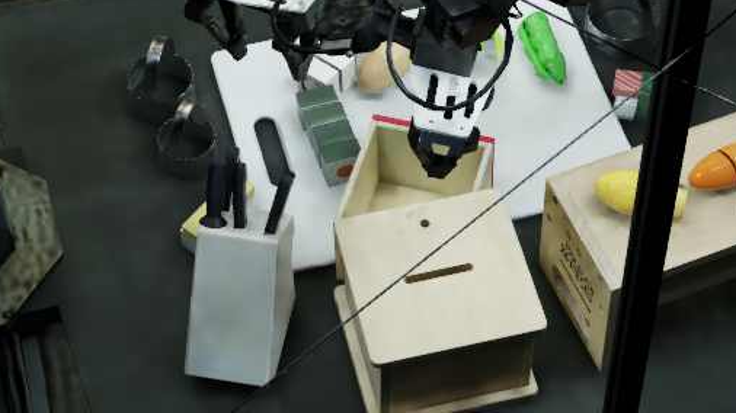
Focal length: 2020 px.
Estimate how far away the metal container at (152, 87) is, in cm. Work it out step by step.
Actual size ≈ 6.9 cm
Edge pixels: (131, 107), (183, 59)
Size in the image = √((183 − 131)² + (107 − 59)²) = 71 px
Depth = focal length × actual size / size in the image = 2020 × 6.9 / 71 = 196.3 cm
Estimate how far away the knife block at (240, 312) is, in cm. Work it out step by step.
Actual size ≈ 15.1 cm
Edge pixels: (234, 382), (251, 207)
Size in the image = √((251 − 234)² + (382 − 207)²) = 176 px
Depth = focal length × actual size / size in the image = 2020 × 15.1 / 176 = 173.3 cm
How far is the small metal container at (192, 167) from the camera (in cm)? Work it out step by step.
Actual size ≈ 5.4 cm
Edge pixels: (158, 143), (214, 135)
Size in the image = √((214 − 158)² + (143 − 135)²) = 57 px
Depth = focal length × actual size / size in the image = 2020 × 5.4 / 57 = 191.4 cm
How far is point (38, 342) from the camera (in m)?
1.798
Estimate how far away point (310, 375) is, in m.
1.781
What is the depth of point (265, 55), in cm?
200.6
